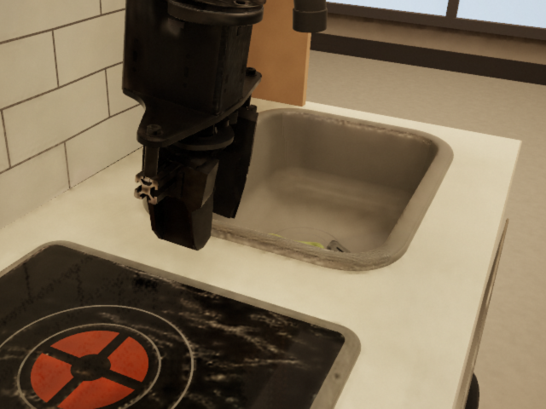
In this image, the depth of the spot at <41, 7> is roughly 375 millimetres.
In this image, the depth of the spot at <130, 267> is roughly 349 millimetres.
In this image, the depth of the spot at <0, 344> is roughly 288 millimetres.
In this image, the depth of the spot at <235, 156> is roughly 295 millimetres.
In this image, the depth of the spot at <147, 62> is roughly 259 millimetres.
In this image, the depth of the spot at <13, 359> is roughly 280 millimetres.
